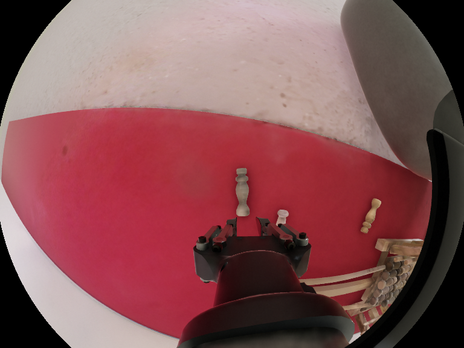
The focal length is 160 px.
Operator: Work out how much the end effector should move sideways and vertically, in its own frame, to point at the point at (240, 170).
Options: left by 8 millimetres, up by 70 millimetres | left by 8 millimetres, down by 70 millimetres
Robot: left by 8 millimetres, up by 70 millimetres
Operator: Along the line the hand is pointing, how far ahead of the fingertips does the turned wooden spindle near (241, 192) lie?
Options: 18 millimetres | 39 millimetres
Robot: 18 millimetres
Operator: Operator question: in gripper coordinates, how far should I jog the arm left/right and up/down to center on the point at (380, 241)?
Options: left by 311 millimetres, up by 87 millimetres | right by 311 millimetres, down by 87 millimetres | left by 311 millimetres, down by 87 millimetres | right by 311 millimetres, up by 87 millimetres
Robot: right by 311 millimetres, down by 87 millimetres
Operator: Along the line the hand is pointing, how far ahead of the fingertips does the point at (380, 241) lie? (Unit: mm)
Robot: 13 millimetres
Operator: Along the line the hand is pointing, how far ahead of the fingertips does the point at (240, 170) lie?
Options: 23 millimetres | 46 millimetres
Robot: 23 millimetres
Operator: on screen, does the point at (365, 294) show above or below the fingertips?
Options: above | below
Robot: below
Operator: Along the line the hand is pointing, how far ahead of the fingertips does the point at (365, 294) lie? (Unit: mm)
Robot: 14 millimetres
